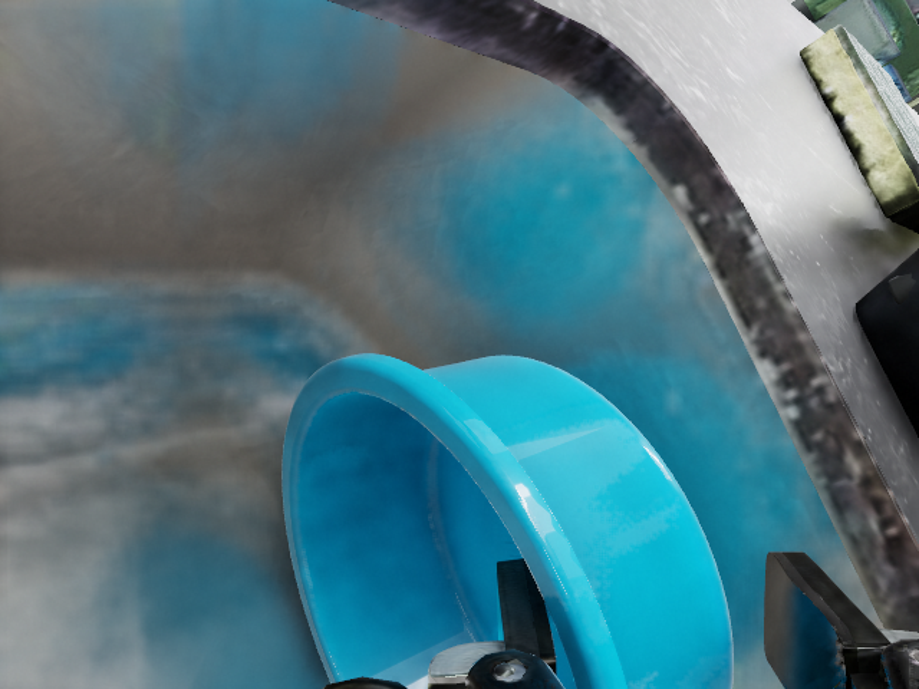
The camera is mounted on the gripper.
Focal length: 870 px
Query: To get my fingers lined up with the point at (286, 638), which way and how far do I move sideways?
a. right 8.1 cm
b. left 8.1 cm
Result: b.
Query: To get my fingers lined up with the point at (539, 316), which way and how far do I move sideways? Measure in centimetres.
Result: left 1.5 cm
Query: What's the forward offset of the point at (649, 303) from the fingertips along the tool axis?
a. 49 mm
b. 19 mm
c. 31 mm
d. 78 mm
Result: a.
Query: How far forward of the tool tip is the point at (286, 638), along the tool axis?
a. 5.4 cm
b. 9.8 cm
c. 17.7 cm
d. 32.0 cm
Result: a.
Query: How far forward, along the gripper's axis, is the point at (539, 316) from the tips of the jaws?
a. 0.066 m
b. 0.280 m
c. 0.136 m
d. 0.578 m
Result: a.
